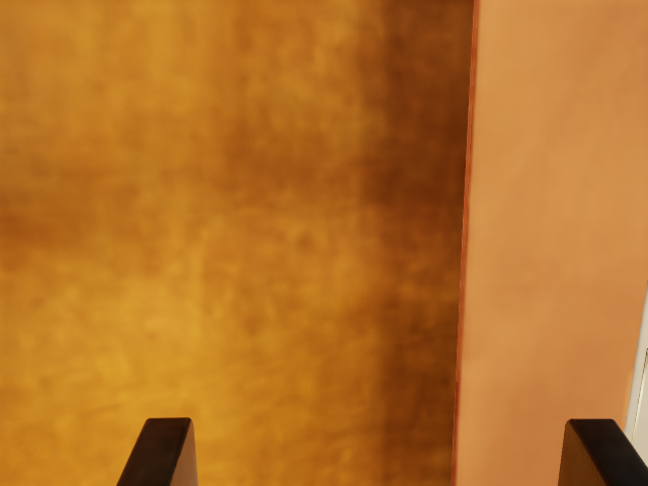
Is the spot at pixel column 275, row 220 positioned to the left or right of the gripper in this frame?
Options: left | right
left

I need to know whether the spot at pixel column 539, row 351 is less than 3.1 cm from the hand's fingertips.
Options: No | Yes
No

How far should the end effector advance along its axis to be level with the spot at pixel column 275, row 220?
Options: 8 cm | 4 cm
8 cm

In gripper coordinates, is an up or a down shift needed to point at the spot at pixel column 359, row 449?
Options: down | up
down

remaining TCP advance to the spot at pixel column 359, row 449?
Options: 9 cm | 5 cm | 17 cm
9 cm

